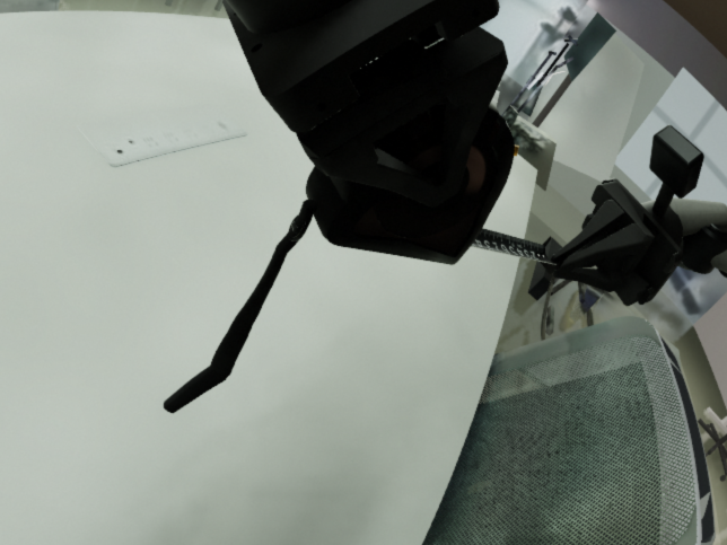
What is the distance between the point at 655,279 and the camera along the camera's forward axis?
1.024ft

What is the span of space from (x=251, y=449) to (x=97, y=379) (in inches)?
5.88

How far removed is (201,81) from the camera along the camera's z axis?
79.0 centimetres

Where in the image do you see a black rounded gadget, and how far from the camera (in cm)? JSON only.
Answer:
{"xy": [409, 220], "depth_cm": 18.9}

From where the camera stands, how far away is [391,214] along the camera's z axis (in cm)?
18.2

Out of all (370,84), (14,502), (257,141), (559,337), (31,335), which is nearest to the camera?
(370,84)

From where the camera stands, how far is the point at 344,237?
0.18 metres

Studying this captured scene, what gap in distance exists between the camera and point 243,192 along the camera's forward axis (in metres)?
0.61

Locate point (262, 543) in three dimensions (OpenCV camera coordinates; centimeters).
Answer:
(-7.8, 22.6, 29.9)

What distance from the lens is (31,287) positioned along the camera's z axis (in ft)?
1.06

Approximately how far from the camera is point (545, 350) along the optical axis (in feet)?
1.99

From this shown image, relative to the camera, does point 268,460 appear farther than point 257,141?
No

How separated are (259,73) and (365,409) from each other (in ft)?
1.36

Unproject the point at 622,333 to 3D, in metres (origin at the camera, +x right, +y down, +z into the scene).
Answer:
(0.361, 0.092, 0.521)

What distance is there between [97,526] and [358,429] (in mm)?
273

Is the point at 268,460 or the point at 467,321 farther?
the point at 467,321

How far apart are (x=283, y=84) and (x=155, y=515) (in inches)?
12.85

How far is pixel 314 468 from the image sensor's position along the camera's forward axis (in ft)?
1.23
